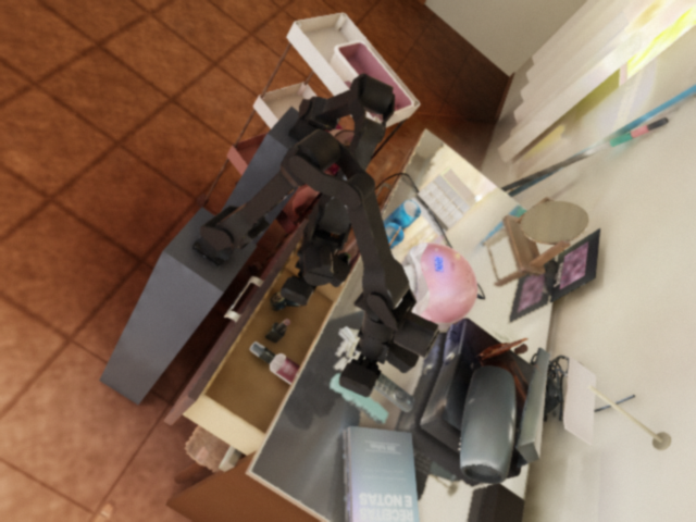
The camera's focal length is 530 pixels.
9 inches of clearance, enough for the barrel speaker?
yes

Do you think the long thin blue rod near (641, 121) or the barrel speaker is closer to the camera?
barrel speaker

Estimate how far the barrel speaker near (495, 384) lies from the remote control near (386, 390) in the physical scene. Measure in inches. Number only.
8.5

